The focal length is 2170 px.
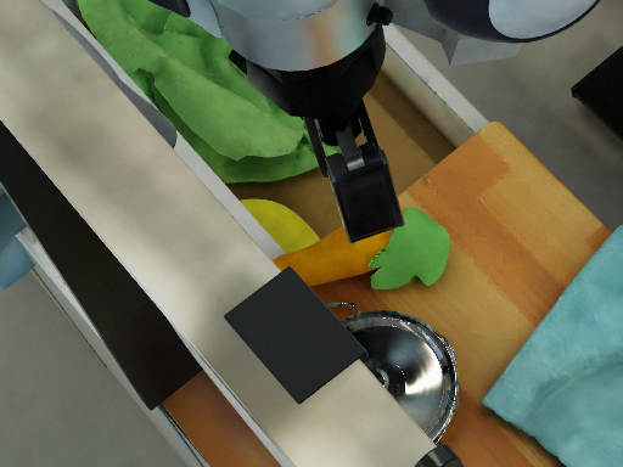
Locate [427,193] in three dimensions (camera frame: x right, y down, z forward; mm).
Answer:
(75, -25, 1396)

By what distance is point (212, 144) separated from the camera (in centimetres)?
149.6

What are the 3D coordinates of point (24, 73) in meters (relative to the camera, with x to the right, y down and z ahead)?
(-0.123, -0.069, 0.931)

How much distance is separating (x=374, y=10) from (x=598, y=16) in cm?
103.5

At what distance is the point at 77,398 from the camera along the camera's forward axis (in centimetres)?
201.6

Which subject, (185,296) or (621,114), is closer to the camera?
(185,296)

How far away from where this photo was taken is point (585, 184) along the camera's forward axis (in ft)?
6.59

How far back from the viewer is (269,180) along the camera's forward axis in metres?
1.52

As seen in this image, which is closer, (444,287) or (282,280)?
(282,280)

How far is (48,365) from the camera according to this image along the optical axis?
203.6cm

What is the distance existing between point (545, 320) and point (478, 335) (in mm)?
46

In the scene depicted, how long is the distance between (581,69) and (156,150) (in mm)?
1206

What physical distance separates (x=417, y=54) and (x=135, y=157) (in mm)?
578

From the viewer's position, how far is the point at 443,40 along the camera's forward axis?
109.7cm

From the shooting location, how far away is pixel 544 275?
1.36 m

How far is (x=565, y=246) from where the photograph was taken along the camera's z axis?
53.62 inches

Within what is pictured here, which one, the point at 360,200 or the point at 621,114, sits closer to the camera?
the point at 360,200
